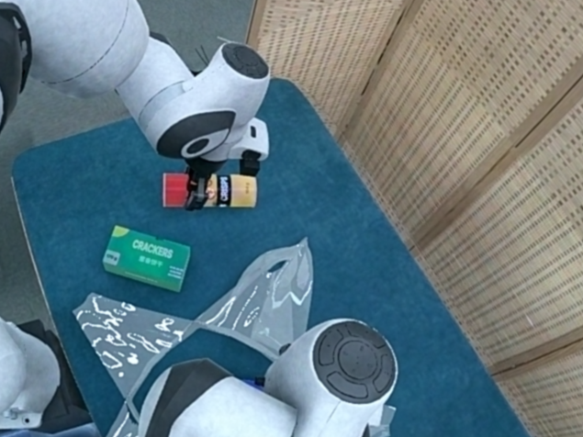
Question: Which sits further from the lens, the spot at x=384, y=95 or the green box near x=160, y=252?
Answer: spot at x=384, y=95

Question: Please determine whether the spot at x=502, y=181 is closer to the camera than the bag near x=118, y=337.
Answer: no

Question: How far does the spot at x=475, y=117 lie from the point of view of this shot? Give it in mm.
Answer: 1107

